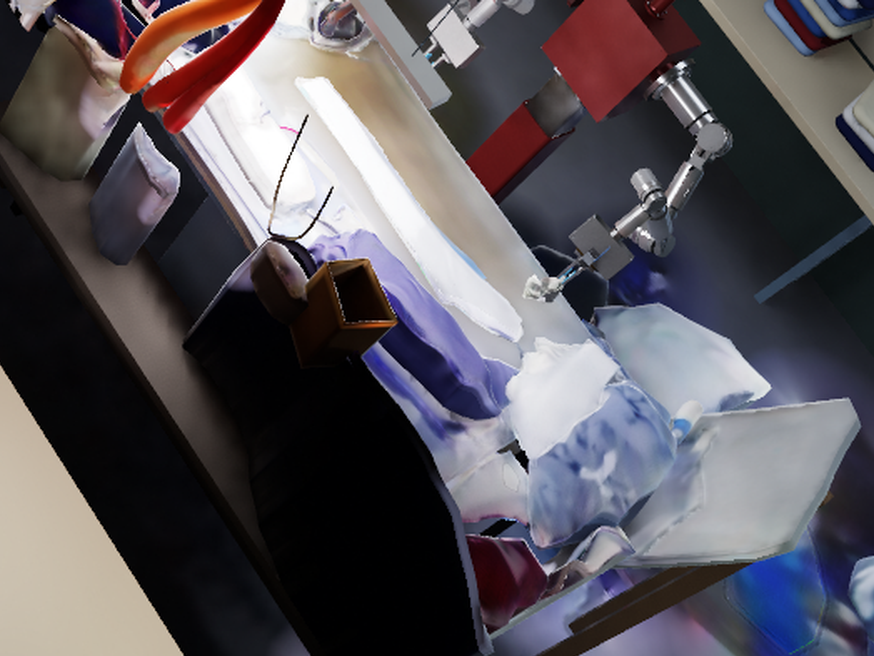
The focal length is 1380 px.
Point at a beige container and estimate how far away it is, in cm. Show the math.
Location: (62, 107)
Endpoints: (23, 78), (113, 128)
Size in the image = sqrt((113 - 23)^2 + (128 - 78)^2) = 103 px
Actual size: about 24.3 cm
Depth = focal length * actual size / size in the image = 1380 * 24.3 / 103 = 325.6 cm
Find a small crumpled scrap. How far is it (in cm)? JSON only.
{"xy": [537, 287], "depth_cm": 345.2}
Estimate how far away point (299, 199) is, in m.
3.23
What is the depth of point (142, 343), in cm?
339.0
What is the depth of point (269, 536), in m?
3.26
